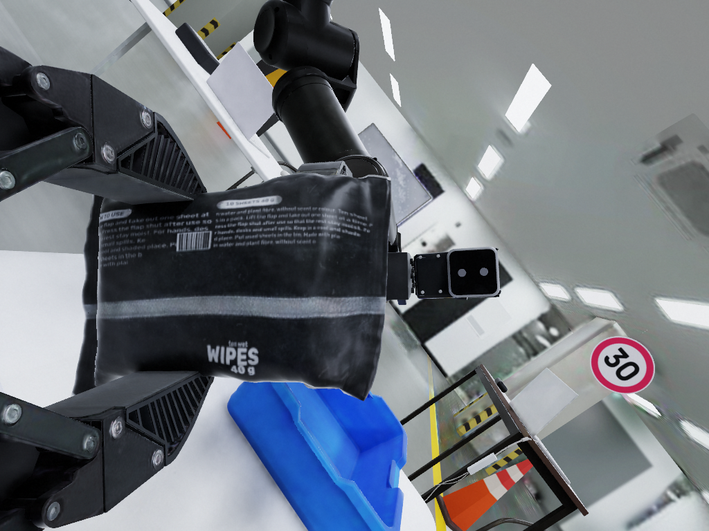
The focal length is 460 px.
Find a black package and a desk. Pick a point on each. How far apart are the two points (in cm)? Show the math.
Black package: at (315, 283), depth ≈ 16.1 cm
Desk: at (568, 494), depth ≈ 161.6 cm
Offset across the image ≈ 111.0 cm
Depth offset = 161.6 - 16.1 = 145.5 cm
Total distance = √(offset across the image² + depth offset²) = √(111.0² + 145.5²) = 183.0 cm
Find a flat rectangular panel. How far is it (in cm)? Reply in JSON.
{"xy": [247, 101], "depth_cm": 199.3}
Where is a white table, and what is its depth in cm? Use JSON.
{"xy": [248, 150], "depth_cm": 186.0}
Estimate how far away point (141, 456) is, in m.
0.13
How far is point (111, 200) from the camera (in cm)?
18.4
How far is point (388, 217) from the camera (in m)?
0.18
